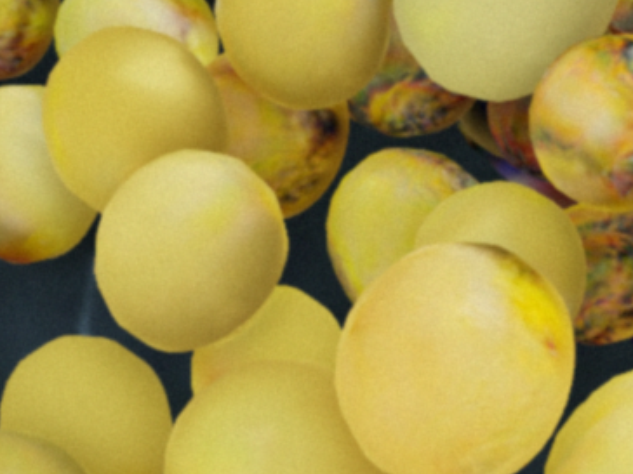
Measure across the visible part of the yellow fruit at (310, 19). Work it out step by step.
True size: about 2.9 cm
Edge pixels: (216, 19), (389, 19)
Size in the image = 389 - 216 = 173 px
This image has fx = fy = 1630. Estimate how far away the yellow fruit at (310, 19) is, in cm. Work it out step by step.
Distance = focal length * true size / size in the image = 1630 * 2.9 / 173 = 27.3 cm
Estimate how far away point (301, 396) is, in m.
0.23
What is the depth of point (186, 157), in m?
0.25
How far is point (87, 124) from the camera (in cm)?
26.0
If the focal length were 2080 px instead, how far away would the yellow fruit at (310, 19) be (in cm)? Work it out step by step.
Distance = focal length * true size / size in the image = 2080 * 2.9 / 173 = 34.9 cm
